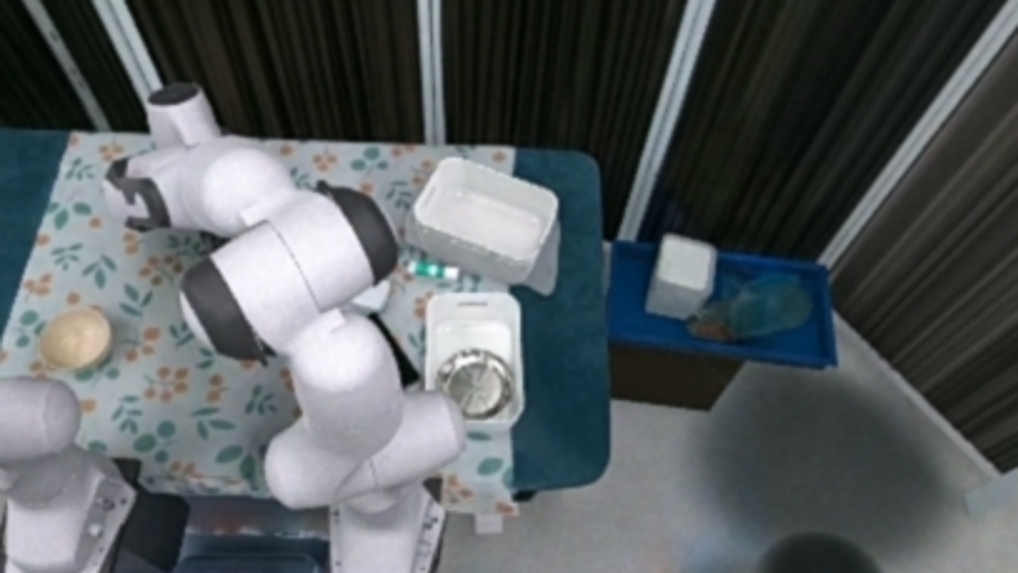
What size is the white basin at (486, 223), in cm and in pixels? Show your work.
True size ≈ 26.4 cm
Edges: (425, 187), (557, 237)
Size in the image = √((557 − 425)² + (237 − 187)²) = 141 px
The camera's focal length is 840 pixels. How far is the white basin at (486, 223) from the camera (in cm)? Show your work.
Depth = focal length × true size ÷ size in the image = 840 × 26.4 ÷ 141 = 157.3 cm
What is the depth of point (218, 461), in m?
1.40
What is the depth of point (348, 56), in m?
2.06
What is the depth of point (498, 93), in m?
2.15
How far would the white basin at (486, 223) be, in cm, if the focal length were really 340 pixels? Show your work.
Depth = focal length × true size ÷ size in the image = 340 × 26.4 ÷ 141 = 63.7 cm
